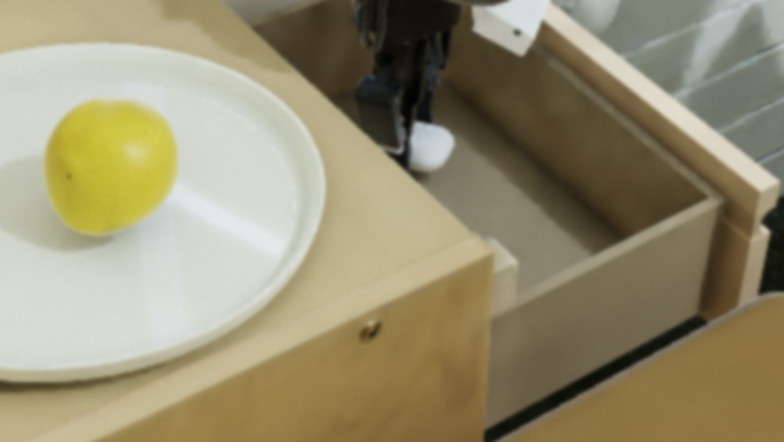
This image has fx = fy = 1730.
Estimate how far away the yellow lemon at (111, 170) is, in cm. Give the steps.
Real span ≈ 7.1 cm
Edges: (111, 96), (111, 234)
Span in pixels = 234 - 96 = 138 px
Depth = focal length · real span / span in pixels = 1730 · 7.1 / 138 = 89.0 cm
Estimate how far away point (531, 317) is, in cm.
105.6
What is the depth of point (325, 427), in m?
0.93
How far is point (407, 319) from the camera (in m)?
0.93
